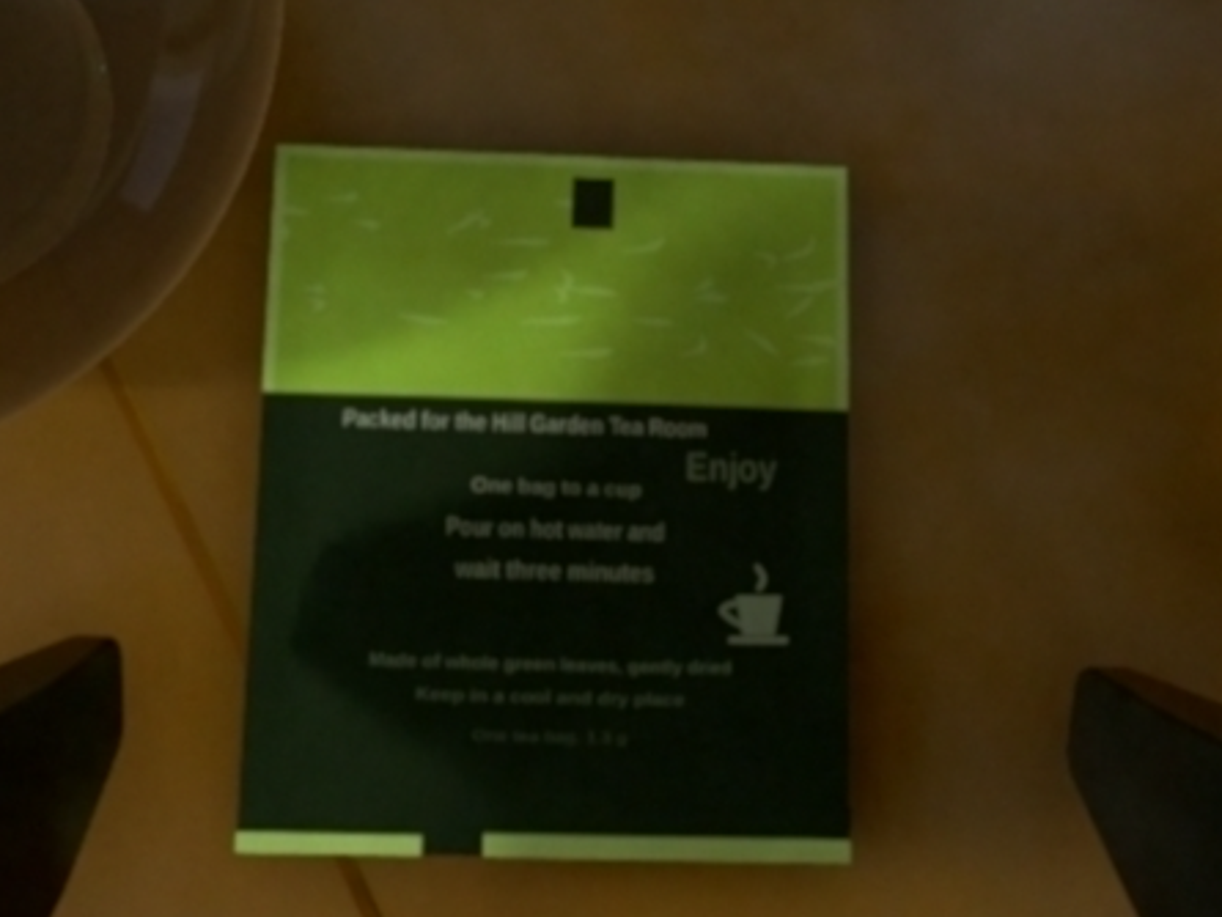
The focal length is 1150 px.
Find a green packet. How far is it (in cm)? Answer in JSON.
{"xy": [545, 415], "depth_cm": 12.4}
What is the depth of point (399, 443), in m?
0.12
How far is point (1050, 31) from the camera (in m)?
0.14
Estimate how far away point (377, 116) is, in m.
0.13
